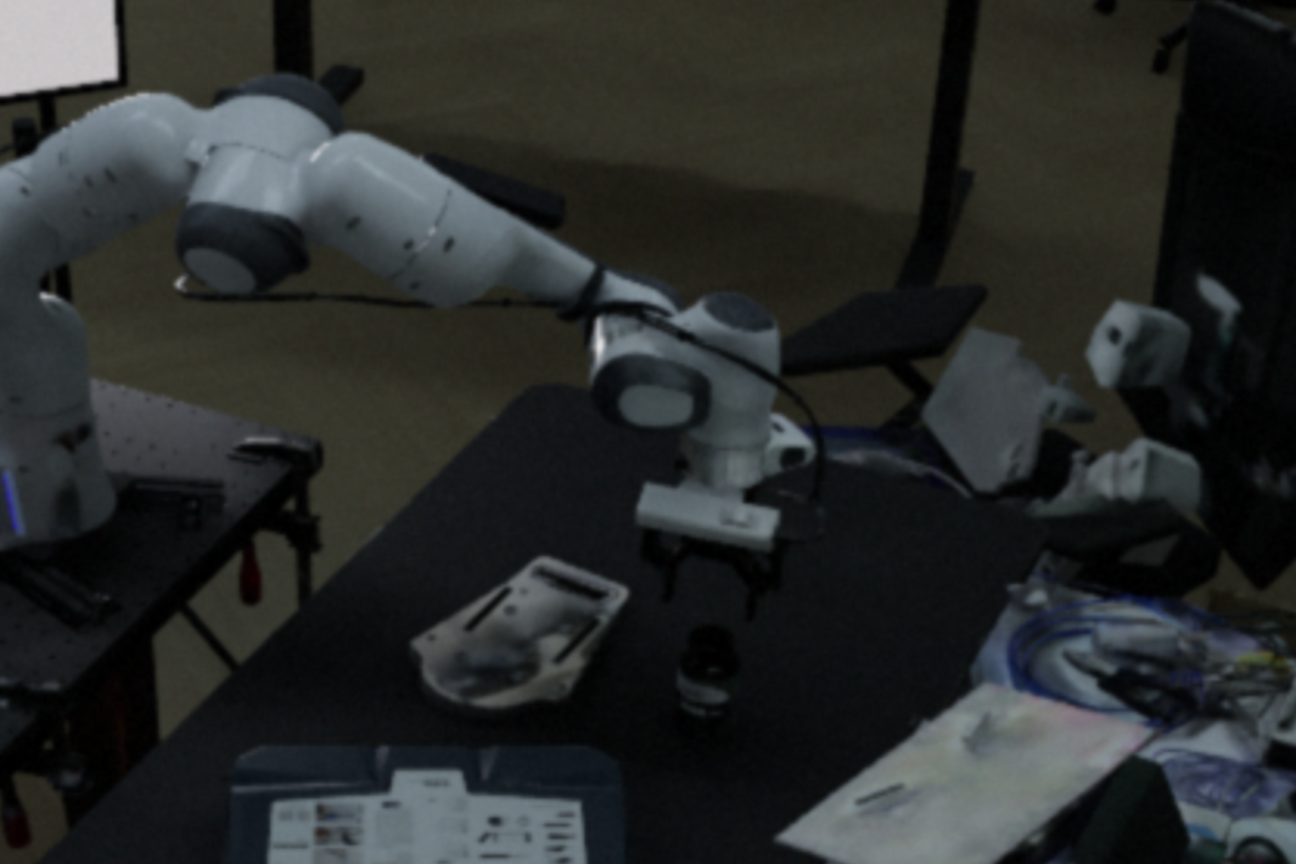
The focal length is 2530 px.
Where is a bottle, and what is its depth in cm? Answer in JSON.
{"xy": [710, 685], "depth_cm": 257.9}
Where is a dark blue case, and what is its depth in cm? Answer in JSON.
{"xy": [458, 831], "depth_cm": 234.6}
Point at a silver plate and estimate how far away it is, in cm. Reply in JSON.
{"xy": [523, 635], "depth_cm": 272.0}
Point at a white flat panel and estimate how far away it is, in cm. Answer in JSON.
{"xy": [977, 772], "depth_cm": 232.7}
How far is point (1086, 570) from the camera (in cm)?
320.2
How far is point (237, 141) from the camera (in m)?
2.26
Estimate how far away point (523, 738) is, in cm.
261.0
